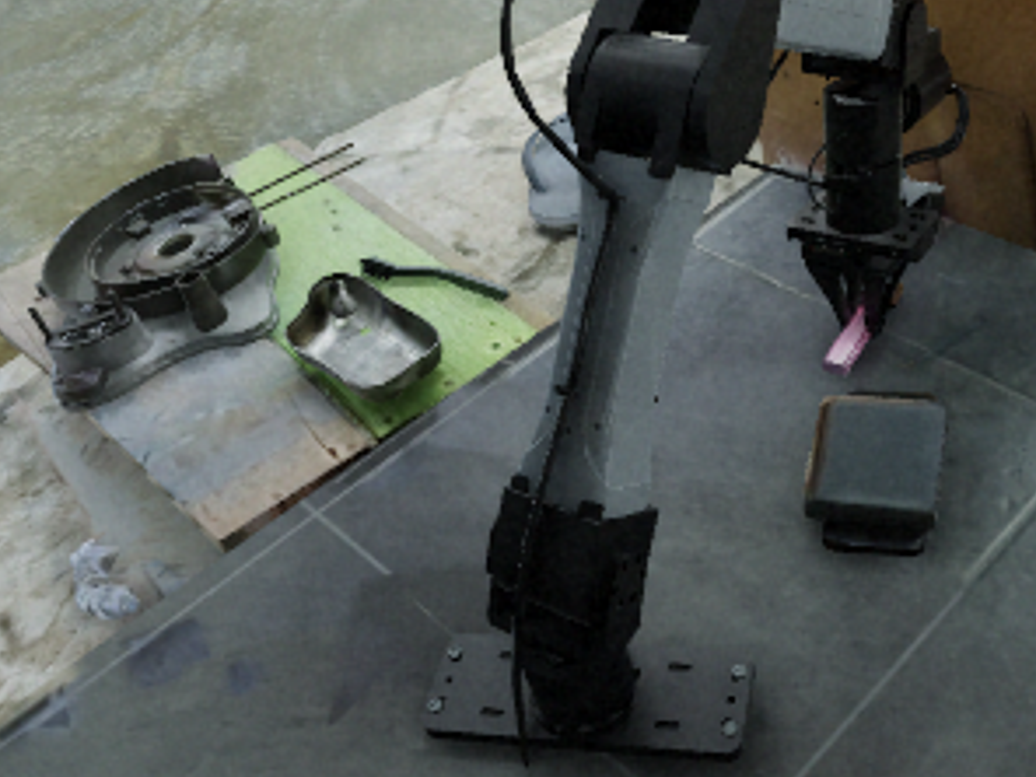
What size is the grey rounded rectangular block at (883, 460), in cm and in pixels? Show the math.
Physical span ~ 8.8 cm
Edge pixels: (812, 453), (941, 467)
Span in the image = sqrt((941 - 812)**2 + (467 - 453)**2) = 130 px
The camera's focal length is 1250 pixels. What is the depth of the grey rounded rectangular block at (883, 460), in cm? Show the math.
Distance = focal length * physical span / span in the image = 1250 * 8.8 / 130 = 84.6 cm
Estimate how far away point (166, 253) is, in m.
1.242
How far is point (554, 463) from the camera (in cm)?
68.3
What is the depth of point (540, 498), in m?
0.675
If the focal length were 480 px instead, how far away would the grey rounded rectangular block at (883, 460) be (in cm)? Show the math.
Distance = focal length * physical span / span in the image = 480 * 8.8 / 130 = 32.5 cm
